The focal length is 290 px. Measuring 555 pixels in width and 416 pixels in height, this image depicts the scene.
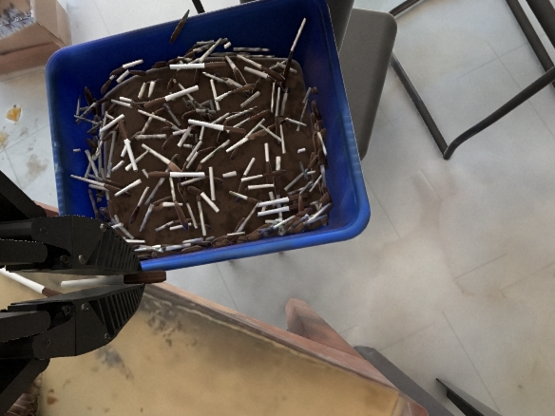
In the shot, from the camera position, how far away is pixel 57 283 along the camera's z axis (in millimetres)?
201

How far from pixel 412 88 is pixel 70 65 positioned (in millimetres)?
1075

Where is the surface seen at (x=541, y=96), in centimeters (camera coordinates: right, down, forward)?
(86.3, -34.3, 117.0)

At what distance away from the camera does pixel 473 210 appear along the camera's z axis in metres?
1.066

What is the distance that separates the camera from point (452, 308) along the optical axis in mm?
984

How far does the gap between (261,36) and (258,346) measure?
361 mm

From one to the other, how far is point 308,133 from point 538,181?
1050mm

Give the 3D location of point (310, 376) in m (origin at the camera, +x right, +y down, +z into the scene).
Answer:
(0.019, 0.116, 0.187)

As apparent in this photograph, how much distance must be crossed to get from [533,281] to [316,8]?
1101mm

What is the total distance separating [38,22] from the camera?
1031 millimetres

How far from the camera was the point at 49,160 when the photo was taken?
1.100 meters

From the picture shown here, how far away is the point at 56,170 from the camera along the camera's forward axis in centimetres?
31.5

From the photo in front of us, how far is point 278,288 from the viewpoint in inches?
38.80

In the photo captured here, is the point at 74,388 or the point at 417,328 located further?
the point at 417,328

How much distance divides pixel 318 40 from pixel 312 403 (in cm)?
36.3

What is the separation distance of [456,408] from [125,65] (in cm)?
121.7

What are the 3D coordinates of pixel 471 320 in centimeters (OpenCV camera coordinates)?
(60.0, 38.1, 97.6)

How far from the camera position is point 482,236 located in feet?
3.426

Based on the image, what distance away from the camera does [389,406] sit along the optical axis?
18.2 cm
